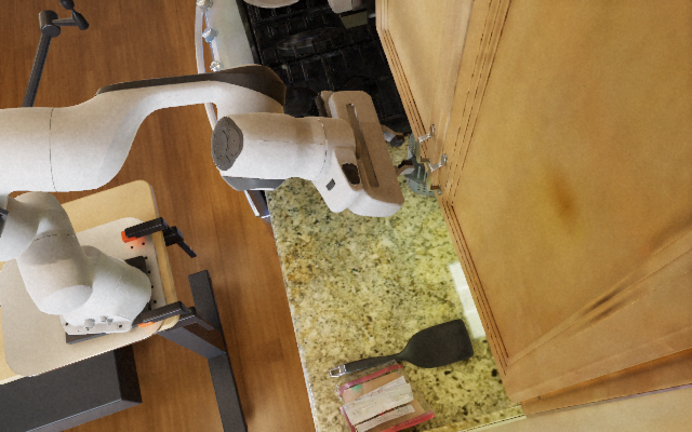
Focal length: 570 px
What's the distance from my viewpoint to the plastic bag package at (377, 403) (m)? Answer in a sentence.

It's roughly 1.23 m from the lens.

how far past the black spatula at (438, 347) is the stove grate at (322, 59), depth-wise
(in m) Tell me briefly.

Looks like 0.28 m.

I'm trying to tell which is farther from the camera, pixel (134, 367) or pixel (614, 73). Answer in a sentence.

Pixel (134, 367) is the farther one.

